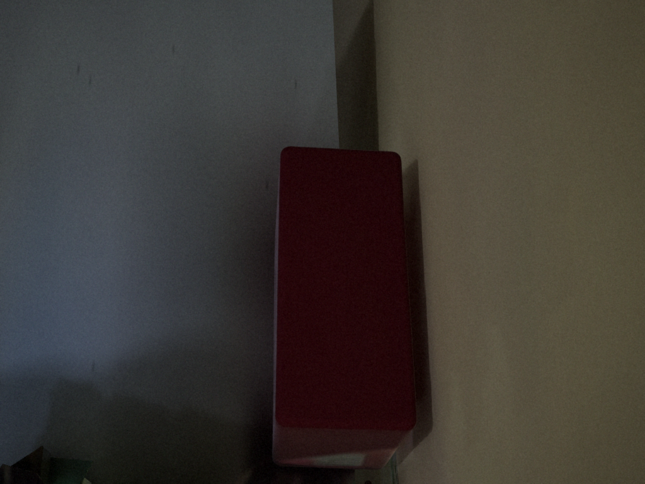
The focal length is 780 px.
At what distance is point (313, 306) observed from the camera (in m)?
0.56

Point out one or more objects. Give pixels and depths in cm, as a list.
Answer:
- dark red box [366, 380]: 53.6 cm

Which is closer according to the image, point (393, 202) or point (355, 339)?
point (355, 339)

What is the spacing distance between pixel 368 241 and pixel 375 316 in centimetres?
5.9

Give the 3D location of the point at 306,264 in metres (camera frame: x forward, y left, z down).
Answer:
(0.570, 0.012, 0.016)

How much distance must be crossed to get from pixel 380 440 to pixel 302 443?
57 mm

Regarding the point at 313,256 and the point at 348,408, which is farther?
the point at 313,256

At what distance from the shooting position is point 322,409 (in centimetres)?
52.5

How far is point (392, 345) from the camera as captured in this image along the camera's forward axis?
21.60 inches

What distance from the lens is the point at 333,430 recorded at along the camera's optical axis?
529 mm

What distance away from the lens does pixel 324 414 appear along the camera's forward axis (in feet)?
1.72

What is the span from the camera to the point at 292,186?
596 mm

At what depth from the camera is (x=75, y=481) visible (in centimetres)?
60.1

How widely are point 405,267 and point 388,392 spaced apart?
3.77 inches

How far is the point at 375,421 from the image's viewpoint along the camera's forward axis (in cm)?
52.5

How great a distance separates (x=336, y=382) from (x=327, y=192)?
14.9cm

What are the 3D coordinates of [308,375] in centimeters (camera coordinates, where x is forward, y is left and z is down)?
(53.4, 1.0, 9.2)
